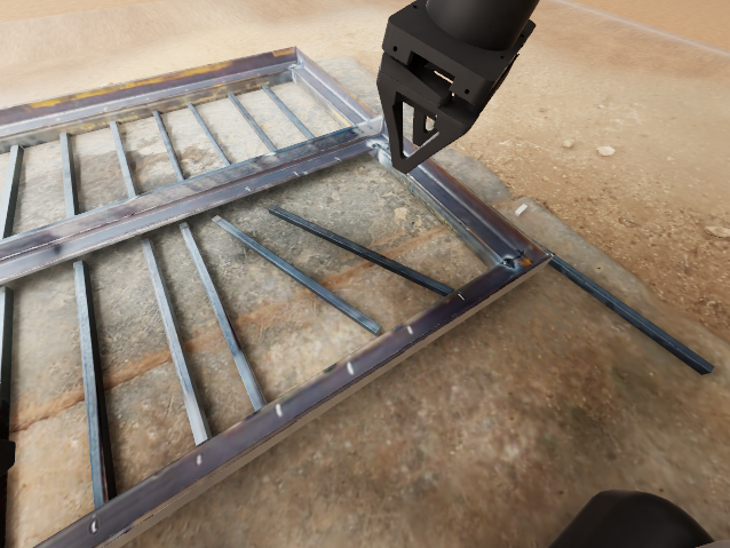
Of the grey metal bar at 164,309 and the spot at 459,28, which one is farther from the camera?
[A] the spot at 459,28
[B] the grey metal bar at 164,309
[B]
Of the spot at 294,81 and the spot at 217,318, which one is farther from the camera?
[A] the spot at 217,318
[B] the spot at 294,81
[B]
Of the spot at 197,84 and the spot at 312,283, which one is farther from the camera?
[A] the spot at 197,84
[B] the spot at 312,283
[A]
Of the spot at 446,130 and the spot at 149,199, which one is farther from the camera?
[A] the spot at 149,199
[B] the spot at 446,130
[A]
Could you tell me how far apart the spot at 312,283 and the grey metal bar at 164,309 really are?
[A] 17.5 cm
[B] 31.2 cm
[A]
